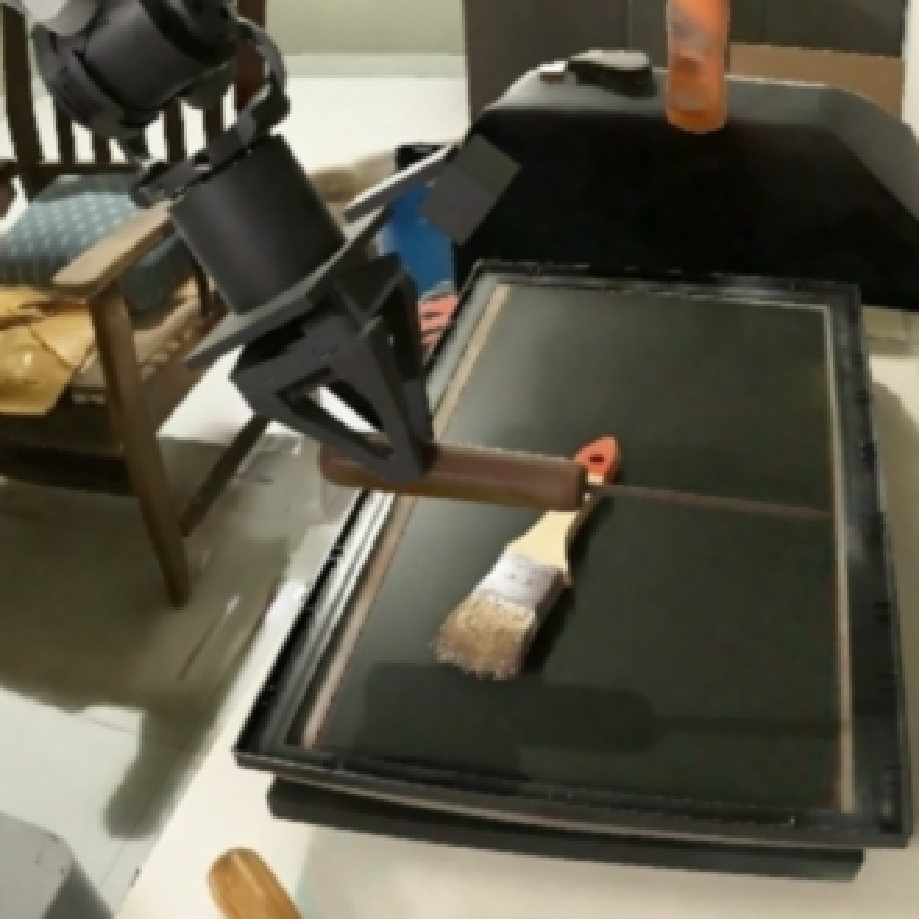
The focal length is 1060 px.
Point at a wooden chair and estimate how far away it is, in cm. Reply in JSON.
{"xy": [121, 452], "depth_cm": 141.4}
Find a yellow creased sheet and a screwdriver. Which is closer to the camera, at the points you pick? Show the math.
Yellow creased sheet: pixel (40, 349), depth: about 143.5 cm
Screwdriver: pixel (455, 472), depth: about 45.1 cm
Compare the depths: 45.1 < 143.5
Closer to the camera: screwdriver
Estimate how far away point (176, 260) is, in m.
1.562
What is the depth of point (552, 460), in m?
0.452
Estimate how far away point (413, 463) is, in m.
0.444
